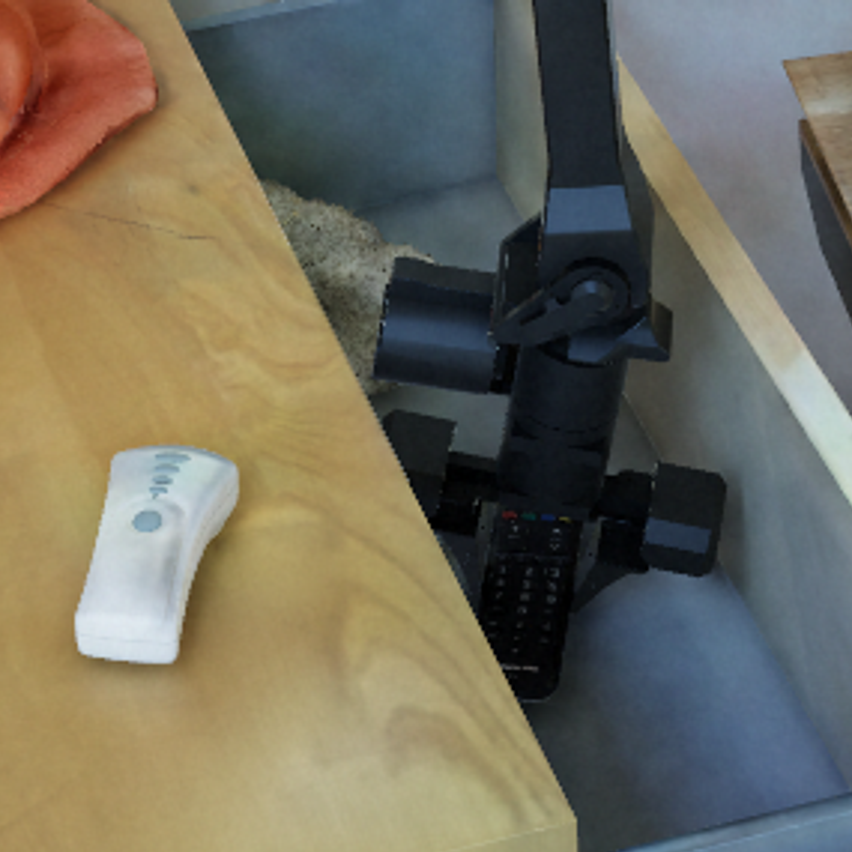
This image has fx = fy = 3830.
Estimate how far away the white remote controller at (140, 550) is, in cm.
175.1
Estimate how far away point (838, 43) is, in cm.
255.6
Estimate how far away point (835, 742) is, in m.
1.993
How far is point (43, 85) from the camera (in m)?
2.091
